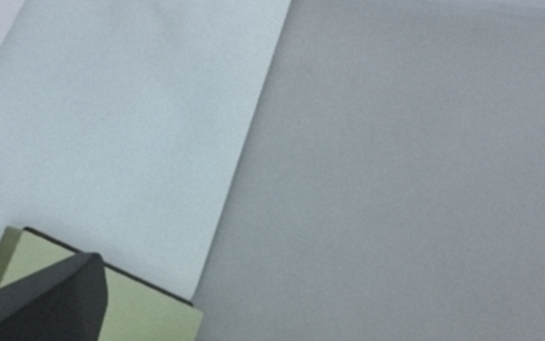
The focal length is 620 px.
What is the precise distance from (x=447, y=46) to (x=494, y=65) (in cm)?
6.8

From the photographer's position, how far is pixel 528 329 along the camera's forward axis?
0.699m

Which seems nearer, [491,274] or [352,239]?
[491,274]

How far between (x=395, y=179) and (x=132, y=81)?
391 millimetres

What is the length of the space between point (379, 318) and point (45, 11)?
20.17 inches

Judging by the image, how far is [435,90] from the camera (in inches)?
32.57

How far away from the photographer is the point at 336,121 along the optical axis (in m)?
0.840

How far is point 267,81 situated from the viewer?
2.897ft

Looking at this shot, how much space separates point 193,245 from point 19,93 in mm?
370

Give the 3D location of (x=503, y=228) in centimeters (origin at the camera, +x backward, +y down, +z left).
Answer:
(-74.5, 7.1, -28.3)

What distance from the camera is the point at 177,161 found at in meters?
0.650

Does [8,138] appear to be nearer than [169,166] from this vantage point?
Yes

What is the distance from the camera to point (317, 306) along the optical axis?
75.6cm

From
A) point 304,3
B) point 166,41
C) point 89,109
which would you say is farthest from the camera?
point 304,3

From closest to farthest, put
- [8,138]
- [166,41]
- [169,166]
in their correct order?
[8,138]
[166,41]
[169,166]

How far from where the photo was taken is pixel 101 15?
47.4 centimetres

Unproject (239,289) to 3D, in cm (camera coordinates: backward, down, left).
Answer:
(-78.4, 15.2, 4.2)

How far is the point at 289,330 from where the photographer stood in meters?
0.752

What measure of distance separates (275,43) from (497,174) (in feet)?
1.133

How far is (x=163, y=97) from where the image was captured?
0.593 m

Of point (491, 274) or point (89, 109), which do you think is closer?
point (89, 109)

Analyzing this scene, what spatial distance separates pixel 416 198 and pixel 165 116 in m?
0.348

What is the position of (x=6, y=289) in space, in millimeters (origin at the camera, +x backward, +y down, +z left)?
(-90, 17, 39)
